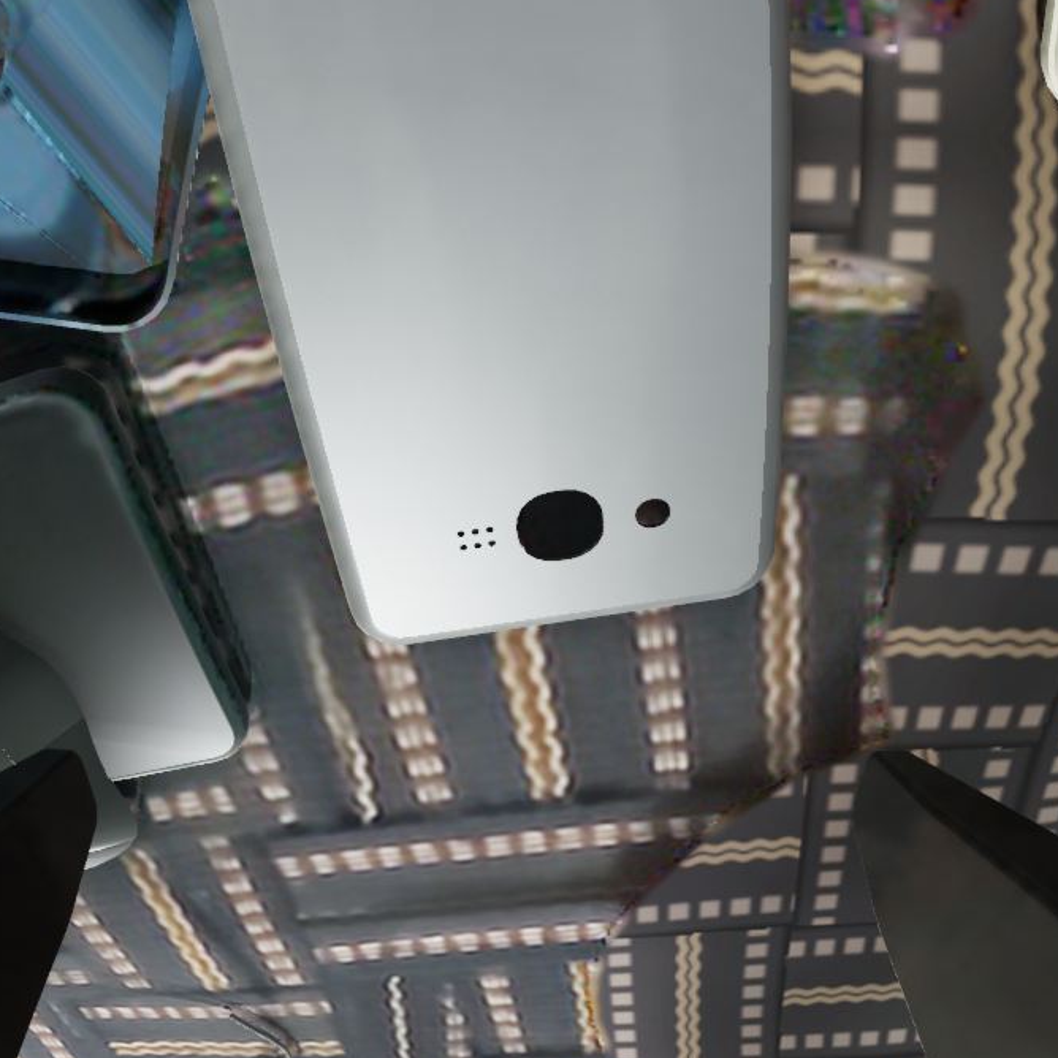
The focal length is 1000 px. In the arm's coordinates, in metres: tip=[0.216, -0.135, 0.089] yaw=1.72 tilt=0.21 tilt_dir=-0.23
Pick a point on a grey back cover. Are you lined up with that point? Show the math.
Grey back cover: pixel (450, 208)
Going straight down, the gripper lands at: (510, 452)
Error right in the image ≈ -0.008 m
Error up in the image ≈ 0.039 m
Image right, in the arm's axes = (cos(yaw), sin(yaw)) = (cos(1.72), sin(1.72)) = (-0.149, 0.989)
Image up, in the arm's axes = (-sin(yaw), cos(yaw)) = (-0.989, -0.149)
Move = error right · image right + error up · image up = -0.008 · (-0.149, 0.989) + 0.039 · (-0.989, -0.149) = (-0.037, -0.014) m
New position = tip + move = (0.216, -0.135) + (-0.037, -0.014) = (0.179, -0.149) m
Distance to move = √((-0.037)² + (-0.014)²) = 0.040 m
Lined up (within 0.02 m)? 0.040 ≥ 0.02, so no
